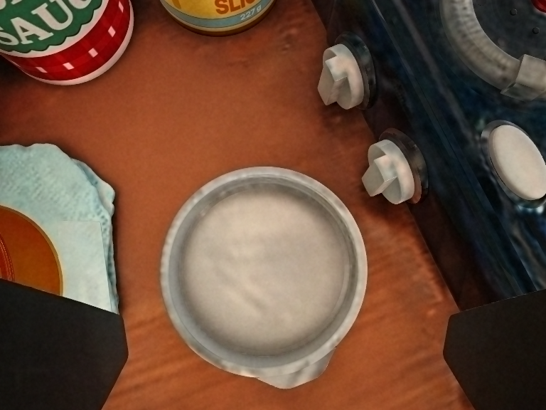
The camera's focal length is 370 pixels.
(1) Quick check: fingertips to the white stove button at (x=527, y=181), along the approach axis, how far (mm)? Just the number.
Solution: 59
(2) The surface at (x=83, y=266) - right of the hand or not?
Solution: no
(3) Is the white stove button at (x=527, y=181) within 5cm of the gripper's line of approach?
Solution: no
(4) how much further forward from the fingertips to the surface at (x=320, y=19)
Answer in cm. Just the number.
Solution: 14.2
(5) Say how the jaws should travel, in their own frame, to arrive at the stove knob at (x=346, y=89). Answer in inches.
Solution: right 1.2 / up 2.0 / forward 3.9
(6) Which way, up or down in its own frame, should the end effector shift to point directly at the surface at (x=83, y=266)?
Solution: down
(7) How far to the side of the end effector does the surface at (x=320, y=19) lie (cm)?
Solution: right 2.2
